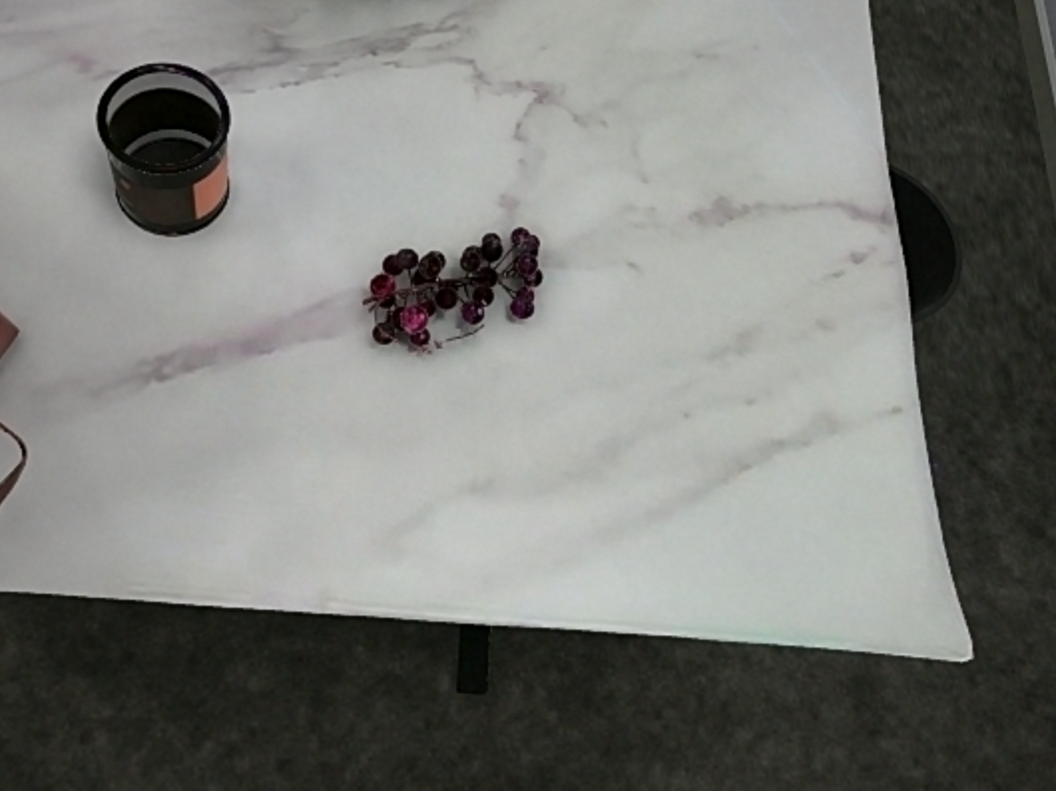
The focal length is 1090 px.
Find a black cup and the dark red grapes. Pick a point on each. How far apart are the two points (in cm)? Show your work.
Black cup: pixel (152, 110), depth ≈ 80.7 cm
Dark red grapes: pixel (389, 291), depth ≈ 79.0 cm
Gap in the image plane ≈ 22.3 cm
Depth gap = 80.7 - 79.0 = 1.7 cm
Straight-line distance = √(gap in the image plane² + depth gap²) = √(22.3² + 1.7²) = 22.4 cm
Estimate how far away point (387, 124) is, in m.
0.89
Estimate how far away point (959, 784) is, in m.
1.47
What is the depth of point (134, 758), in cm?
131.8
